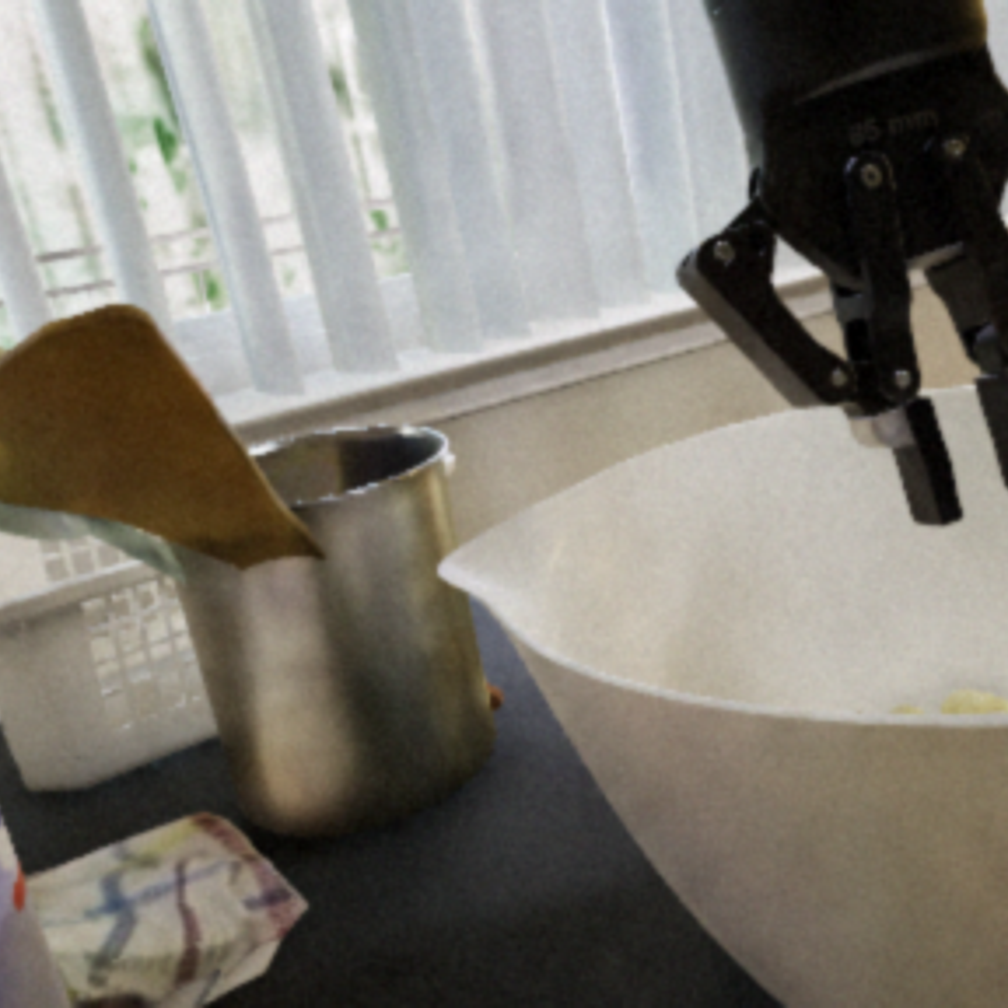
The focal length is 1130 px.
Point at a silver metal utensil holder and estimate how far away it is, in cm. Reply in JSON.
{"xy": [358, 645], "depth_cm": 48.5}
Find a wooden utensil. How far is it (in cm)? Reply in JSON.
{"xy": [96, 432], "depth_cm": 39.6}
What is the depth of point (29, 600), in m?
0.548
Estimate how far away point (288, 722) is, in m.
0.491
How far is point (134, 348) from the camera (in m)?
0.374
